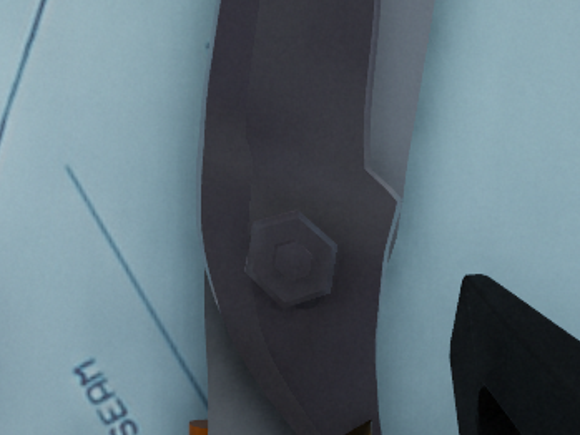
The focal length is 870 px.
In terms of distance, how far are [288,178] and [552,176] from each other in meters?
0.048

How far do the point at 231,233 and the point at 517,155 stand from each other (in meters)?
0.052

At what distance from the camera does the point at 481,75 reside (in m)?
0.147

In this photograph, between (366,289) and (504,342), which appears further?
(366,289)

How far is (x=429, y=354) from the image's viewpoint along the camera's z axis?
15.3cm

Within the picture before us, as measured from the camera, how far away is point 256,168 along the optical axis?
0.427 feet

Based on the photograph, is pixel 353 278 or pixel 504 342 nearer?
pixel 504 342

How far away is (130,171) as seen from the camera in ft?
0.488

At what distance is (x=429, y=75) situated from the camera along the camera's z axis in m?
0.147

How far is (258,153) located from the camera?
0.427 ft

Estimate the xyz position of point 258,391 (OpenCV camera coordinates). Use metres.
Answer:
(-0.005, 0.028, 0.140)

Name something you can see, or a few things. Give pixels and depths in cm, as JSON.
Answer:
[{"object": "orange handled scissors", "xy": [314, 19], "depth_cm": 13.0}]

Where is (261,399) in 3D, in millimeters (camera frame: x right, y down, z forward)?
(-5, 30, 141)

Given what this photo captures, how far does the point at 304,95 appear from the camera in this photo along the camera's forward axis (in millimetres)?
131

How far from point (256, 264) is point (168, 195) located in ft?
0.093

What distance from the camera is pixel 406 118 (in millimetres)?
139

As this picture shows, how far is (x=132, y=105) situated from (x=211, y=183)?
1.04 inches
